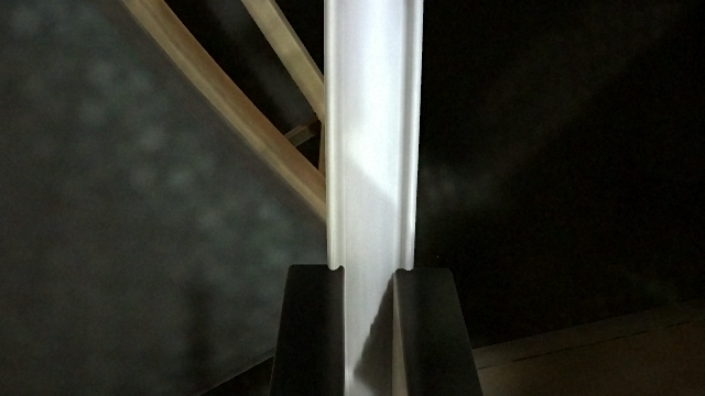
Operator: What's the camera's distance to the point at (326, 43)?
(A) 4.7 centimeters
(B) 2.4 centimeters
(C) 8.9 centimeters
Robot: C
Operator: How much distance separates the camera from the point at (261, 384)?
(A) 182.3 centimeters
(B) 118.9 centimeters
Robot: B
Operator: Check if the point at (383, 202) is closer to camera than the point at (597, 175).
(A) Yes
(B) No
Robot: A
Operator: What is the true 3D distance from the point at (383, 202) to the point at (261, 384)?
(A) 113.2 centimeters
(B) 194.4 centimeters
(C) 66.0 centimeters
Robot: A
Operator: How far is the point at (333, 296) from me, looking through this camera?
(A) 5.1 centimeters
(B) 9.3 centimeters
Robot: B
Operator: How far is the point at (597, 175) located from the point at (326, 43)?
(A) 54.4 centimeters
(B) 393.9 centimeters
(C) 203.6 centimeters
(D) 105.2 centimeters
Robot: D
